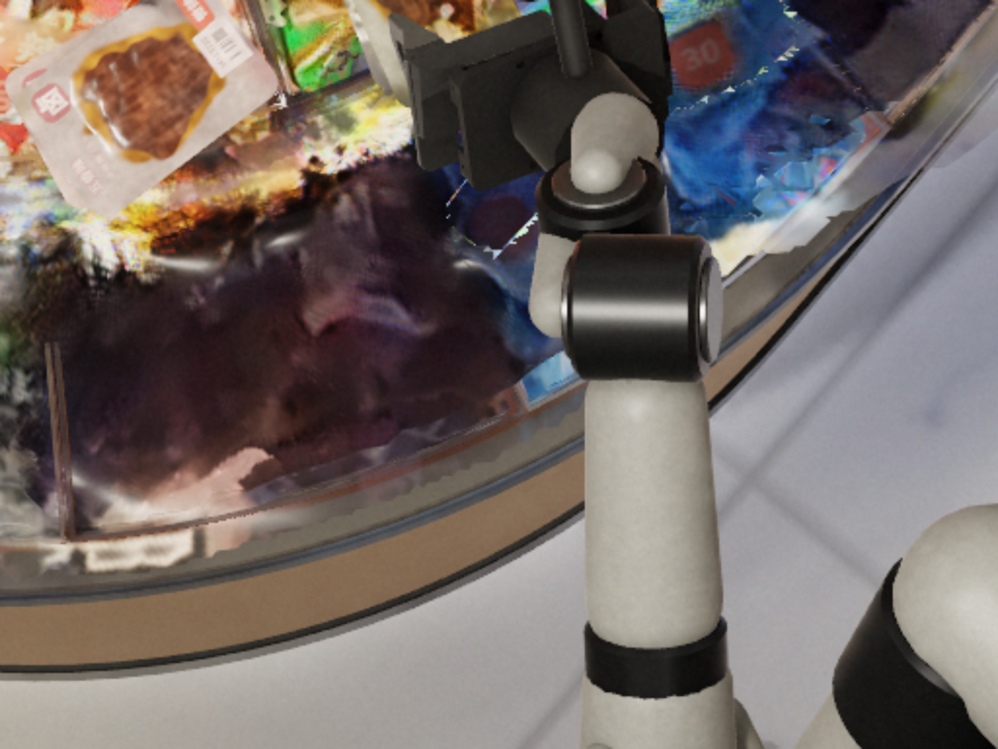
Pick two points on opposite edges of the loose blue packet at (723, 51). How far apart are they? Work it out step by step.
Real size ≈ 5.3 cm
Endpoints: (697, 3), (742, 85)
Apparent size = √((742 − 697)² + (85 − 3)²) = 94 px
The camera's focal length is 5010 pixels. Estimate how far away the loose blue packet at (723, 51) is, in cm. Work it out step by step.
Depth = focal length × real size / apparent size = 5010 × 5.3 / 94 = 282.5 cm
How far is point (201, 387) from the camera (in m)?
2.67
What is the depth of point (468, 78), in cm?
227.1
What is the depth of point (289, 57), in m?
2.48
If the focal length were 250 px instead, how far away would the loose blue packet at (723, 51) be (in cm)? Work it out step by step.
Depth = focal length × real size / apparent size = 250 × 5.3 / 94 = 14.1 cm
